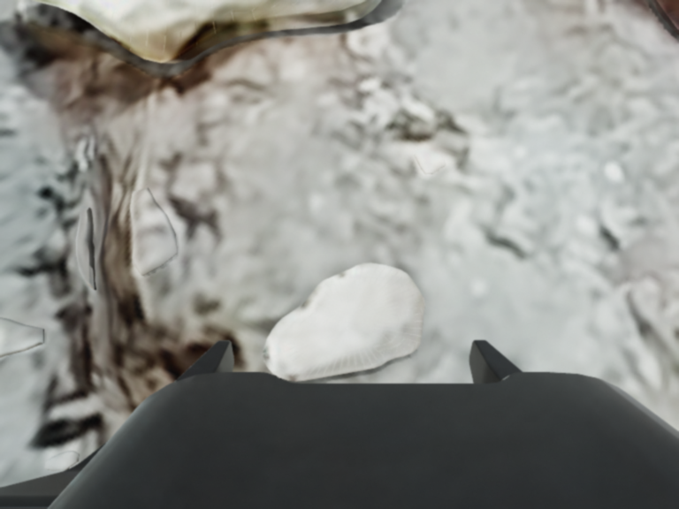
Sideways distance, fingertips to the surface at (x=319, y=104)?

15 mm to the left

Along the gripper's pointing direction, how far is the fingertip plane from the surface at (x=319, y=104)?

About 130 mm

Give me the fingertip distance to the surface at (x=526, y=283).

About 104 mm

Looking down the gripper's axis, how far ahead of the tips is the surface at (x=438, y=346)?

About 40 mm

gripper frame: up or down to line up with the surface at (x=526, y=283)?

Down

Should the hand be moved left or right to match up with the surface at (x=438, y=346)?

Right

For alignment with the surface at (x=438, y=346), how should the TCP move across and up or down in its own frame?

42 mm to the right and 34 mm down

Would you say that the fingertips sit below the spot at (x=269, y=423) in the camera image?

No

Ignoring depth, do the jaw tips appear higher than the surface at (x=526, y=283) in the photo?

No

